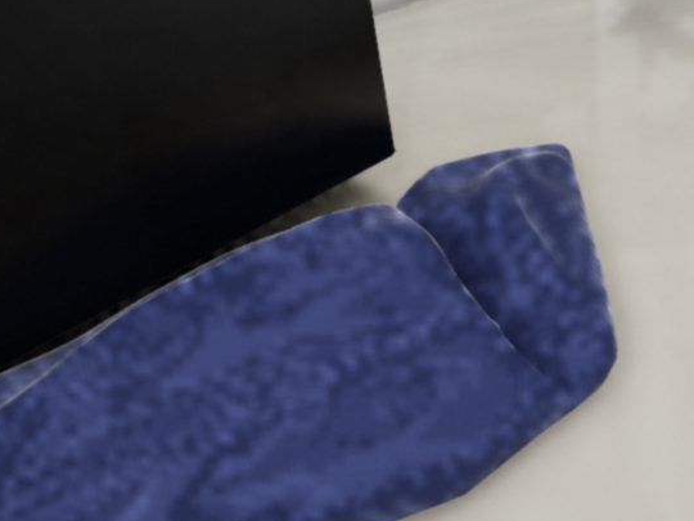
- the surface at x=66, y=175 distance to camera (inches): 3.6
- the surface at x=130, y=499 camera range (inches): 2.5
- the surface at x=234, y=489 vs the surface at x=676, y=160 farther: surface at x=676, y=160
